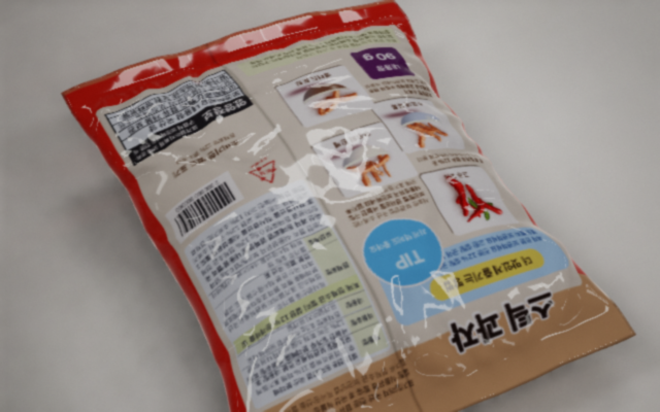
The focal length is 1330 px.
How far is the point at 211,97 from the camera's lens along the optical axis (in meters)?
0.58

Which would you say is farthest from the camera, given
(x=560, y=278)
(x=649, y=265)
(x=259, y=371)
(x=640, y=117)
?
(x=640, y=117)

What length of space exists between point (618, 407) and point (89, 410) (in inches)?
8.52

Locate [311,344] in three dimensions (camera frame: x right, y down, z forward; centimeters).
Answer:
(-0.7, 5.3, 51.0)

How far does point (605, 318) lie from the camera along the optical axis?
0.55 metres

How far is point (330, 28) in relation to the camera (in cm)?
63.4

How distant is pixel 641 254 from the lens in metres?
0.60

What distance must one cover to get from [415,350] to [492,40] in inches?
8.93

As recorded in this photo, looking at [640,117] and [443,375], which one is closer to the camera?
[443,375]

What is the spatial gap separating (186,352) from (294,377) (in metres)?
0.07

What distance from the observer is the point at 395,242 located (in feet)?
1.74

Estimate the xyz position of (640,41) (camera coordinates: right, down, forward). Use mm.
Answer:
(161, -85, 691)

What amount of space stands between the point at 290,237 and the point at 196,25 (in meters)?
0.20

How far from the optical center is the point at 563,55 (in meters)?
0.68

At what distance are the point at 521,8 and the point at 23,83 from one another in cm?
26.1

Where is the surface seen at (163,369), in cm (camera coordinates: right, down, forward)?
(-6.9, 6.8, 55.2)

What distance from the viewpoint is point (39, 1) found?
69.4cm

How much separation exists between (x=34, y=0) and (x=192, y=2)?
3.23 inches

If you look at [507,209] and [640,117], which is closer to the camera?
[507,209]

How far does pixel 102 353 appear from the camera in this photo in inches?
21.88

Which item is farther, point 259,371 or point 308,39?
point 308,39

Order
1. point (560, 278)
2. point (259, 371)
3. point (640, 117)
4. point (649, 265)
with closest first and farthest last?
point (259, 371), point (560, 278), point (649, 265), point (640, 117)

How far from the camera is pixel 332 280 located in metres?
0.52
